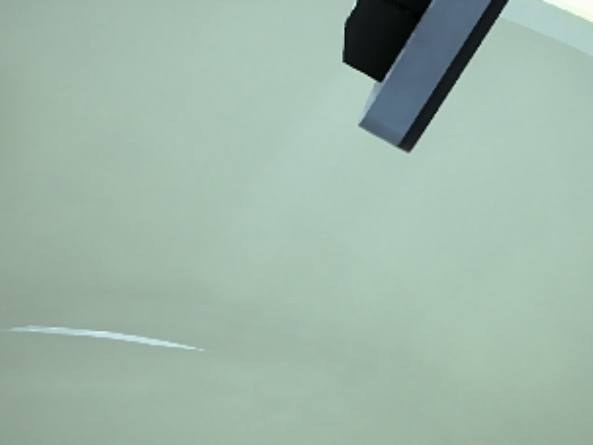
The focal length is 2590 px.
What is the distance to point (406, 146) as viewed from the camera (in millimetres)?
291

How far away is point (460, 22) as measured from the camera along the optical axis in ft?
0.913

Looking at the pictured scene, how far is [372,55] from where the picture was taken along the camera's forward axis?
289 mm

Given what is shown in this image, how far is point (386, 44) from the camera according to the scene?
288 mm
